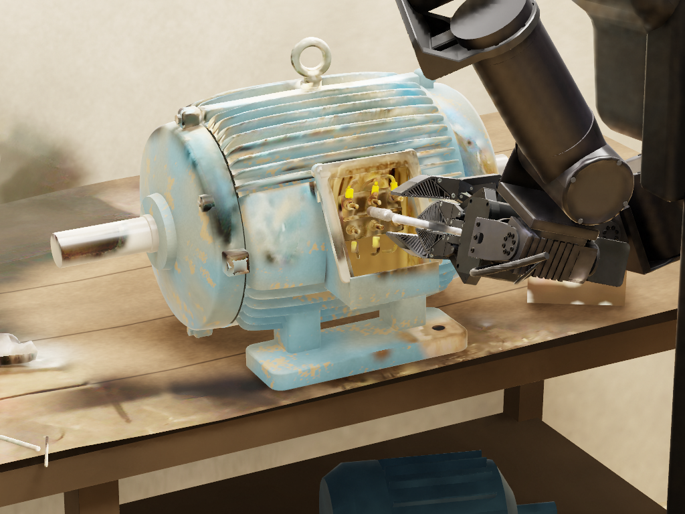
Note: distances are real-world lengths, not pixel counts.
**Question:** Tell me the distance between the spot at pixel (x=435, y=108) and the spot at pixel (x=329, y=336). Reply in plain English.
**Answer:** A straight line from the spot at pixel (x=435, y=108) to the spot at pixel (x=329, y=336) would be 0.31 meters long.

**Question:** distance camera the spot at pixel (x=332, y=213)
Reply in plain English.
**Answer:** The camera sees the spot at pixel (x=332, y=213) at a depth of 2.41 meters.

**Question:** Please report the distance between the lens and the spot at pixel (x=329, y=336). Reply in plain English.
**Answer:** The range from the camera to the spot at pixel (x=329, y=336) is 2.56 meters.

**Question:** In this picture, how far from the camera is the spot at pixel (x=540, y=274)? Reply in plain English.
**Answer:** The estimated depth of the spot at pixel (x=540, y=274) from the camera is 2.03 meters.

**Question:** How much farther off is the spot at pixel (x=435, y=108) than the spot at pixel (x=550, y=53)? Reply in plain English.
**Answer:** Taking the spot at pixel (x=550, y=53) as the reference, the spot at pixel (x=435, y=108) is farther away by 0.65 meters.

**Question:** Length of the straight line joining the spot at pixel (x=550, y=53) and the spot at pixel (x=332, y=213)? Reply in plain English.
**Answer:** As the crow flies, the spot at pixel (x=550, y=53) to the spot at pixel (x=332, y=213) is 0.56 meters.

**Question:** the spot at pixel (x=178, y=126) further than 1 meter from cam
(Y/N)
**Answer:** Y

